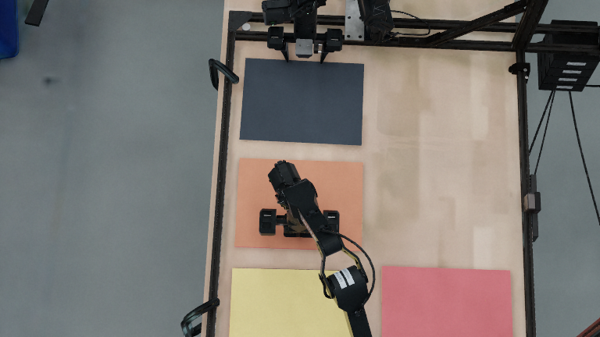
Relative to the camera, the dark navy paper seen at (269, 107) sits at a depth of 2.7 m.
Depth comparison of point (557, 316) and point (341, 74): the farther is point (557, 316).
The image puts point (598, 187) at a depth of 3.5 m.
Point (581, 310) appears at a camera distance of 3.4 m.
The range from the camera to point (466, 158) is 2.7 m.
